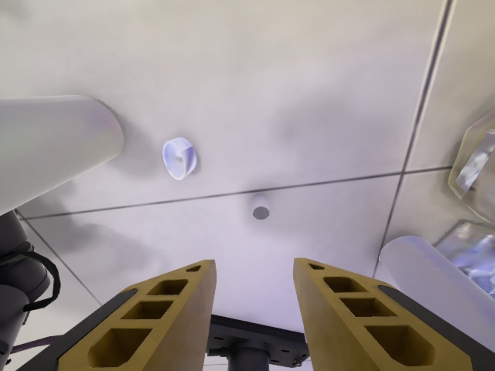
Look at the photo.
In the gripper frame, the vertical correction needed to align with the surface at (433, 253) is 5.2 cm down.
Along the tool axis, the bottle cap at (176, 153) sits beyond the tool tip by 8.8 cm.
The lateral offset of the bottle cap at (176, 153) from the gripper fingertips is 6.8 cm to the left.
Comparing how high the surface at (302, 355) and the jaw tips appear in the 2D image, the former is lower.
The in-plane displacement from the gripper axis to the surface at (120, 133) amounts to 10.9 cm to the left and 6.1 cm up.
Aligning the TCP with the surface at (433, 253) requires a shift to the right.
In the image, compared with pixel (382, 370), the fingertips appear higher.
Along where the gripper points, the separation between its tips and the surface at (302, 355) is 10.5 cm.
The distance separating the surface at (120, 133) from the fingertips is 14.8 cm.
